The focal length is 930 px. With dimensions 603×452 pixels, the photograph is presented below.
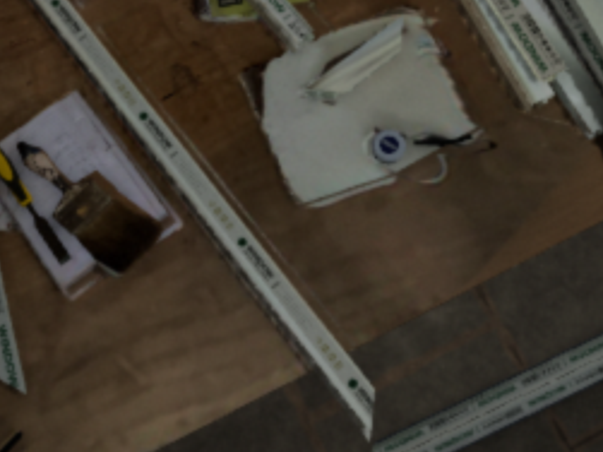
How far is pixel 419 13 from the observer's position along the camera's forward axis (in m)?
1.77

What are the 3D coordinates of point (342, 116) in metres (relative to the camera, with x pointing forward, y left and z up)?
(1.720, -0.075, 0.203)

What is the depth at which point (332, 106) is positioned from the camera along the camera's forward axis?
172.5 centimetres

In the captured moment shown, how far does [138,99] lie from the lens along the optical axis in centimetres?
171.3

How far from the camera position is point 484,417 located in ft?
8.21

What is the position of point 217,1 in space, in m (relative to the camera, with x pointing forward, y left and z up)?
(1.793, 0.165, 0.440)

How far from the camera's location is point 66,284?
166.5 cm

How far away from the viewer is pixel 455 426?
2502 millimetres

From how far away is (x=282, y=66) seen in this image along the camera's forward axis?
1.75m

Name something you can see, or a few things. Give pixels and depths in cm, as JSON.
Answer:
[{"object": "paint brush", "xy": [130, 232], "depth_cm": 166.4}]

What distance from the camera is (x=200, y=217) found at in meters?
1.69
